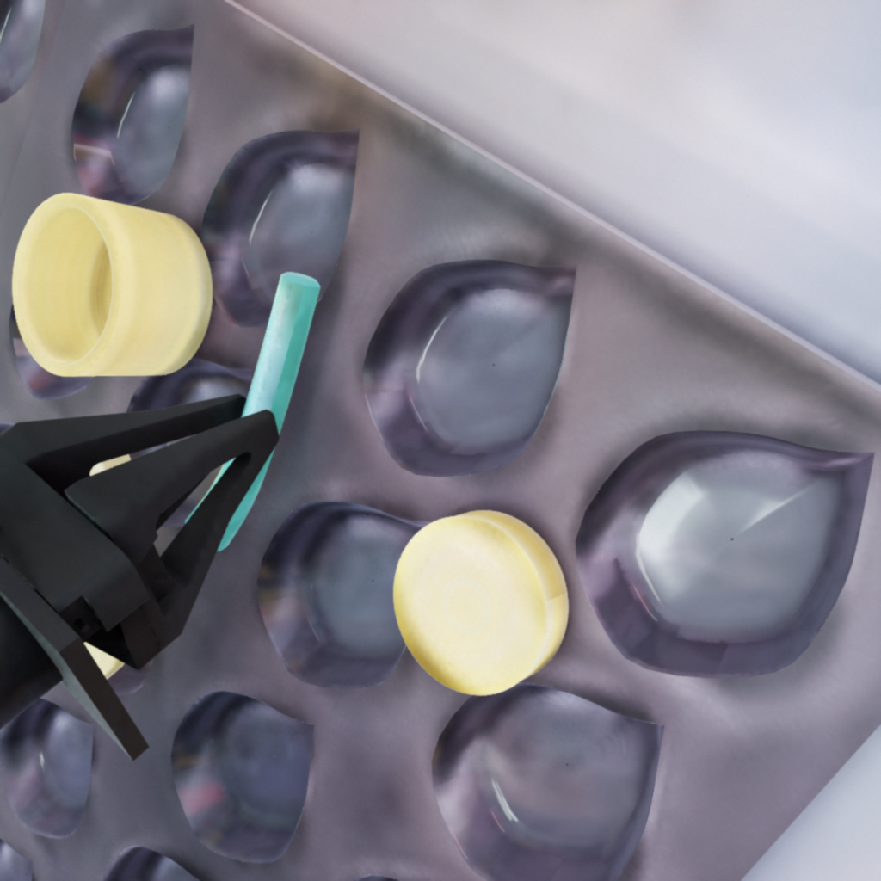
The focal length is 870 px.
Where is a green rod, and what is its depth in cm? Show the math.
Pixel: (266, 394)
Endpoints: (262, 346), (301, 357)
Size in pixels = √((301 - 262)² + (357 - 346)²) = 41 px
Physical size ≈ 1.4 cm
Distance = focal length × physical size / size in pixels = 870 × 1.4 / 41 = 29.7 cm
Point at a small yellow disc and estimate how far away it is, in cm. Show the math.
Pixel: (477, 622)
Endpoints: (433, 522), (526, 677)
Size in pixels = √((526 - 433)² + (677 - 522)²) = 181 px
Physical size ≈ 5.5 cm
Distance = focal length × physical size / size in pixels = 870 × 5.5 / 181 = 26.4 cm
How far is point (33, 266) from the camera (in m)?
0.347
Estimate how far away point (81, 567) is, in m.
0.228
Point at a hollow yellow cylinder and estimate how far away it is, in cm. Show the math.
Pixel: (86, 307)
Endpoints: (12, 284), (212, 284)
Size in pixels = 212 - 12 = 200 px
Physical size ≈ 7.9 cm
Distance = focal length × physical size / size in pixels = 870 × 7.9 / 200 = 34.4 cm
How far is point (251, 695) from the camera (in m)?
0.348
